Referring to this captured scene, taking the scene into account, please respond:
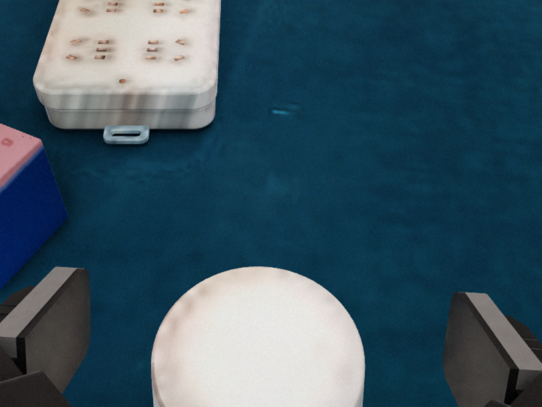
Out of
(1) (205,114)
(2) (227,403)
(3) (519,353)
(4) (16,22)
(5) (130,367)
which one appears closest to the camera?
(3) (519,353)

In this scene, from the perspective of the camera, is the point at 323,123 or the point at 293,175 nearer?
the point at 293,175

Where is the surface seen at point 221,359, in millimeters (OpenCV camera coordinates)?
(-12, 39, 153)

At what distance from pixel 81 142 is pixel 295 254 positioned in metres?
0.129

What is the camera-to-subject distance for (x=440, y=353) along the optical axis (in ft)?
0.819

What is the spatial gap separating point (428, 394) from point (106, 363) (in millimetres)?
126

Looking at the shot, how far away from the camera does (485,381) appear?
120 mm

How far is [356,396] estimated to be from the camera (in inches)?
5.82

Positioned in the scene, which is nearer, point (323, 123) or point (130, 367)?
point (130, 367)

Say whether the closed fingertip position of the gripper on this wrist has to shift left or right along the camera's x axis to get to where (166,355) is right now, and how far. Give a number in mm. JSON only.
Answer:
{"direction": "left", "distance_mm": 26}

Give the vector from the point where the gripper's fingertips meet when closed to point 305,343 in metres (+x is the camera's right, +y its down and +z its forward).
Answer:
(0.009, 0.010, 0.003)

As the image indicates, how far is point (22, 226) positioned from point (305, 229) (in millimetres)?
124

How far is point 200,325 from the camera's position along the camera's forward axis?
6.25 inches

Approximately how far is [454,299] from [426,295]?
128mm

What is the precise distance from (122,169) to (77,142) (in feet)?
0.105

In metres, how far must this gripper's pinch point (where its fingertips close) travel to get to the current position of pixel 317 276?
0.121

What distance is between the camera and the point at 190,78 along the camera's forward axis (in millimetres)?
310

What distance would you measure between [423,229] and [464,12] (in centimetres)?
19.0

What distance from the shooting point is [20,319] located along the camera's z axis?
11.5 cm

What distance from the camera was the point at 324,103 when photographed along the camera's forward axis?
1.132 ft

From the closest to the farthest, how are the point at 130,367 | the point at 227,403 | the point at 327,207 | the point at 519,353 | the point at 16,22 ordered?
the point at 519,353, the point at 227,403, the point at 130,367, the point at 327,207, the point at 16,22

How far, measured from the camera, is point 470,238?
0.287m

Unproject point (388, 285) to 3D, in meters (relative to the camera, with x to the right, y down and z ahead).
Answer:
(0.051, 0.036, 0.269)

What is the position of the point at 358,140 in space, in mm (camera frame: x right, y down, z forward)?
(46, -33, 327)

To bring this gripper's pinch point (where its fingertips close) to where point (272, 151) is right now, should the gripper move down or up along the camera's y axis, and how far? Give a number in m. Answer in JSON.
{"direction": "up", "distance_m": 0.052}

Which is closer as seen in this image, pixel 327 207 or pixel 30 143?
pixel 30 143

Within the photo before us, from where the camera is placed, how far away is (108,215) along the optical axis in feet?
0.951
